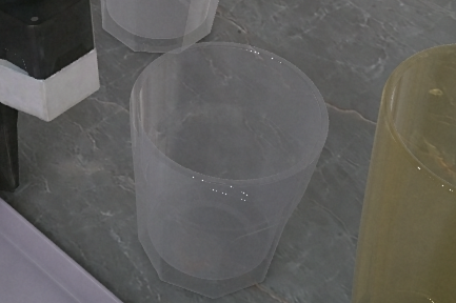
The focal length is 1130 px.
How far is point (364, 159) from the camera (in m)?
0.583
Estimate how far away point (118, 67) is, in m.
0.623
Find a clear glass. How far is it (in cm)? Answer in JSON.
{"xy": [215, 182], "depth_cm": 44.7}
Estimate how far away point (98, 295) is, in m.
0.494
